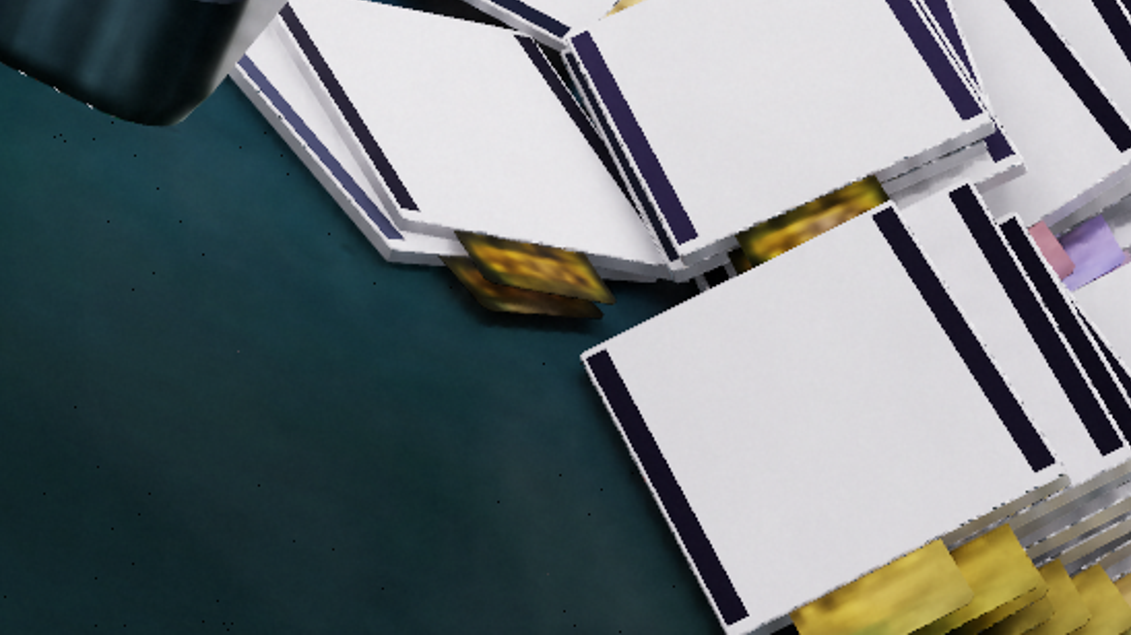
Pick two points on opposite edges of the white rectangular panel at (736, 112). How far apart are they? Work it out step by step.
Physical span: about 4.5 cm
Edge pixels: (631, 165), (925, 18)
Span in pixels = sqrt((925 - 631)^2 + (165 - 18)^2) = 329 px
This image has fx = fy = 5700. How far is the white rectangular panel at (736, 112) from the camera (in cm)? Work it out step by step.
Distance = focal length * physical span / span in pixels = 5700 * 4.5 / 329 = 78.0 cm
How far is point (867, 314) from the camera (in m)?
0.72
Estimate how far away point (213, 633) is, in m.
0.64
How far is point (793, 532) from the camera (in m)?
0.69
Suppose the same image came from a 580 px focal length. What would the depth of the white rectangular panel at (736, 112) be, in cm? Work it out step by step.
Distance = focal length * physical span / span in pixels = 580 * 4.5 / 329 = 7.9 cm
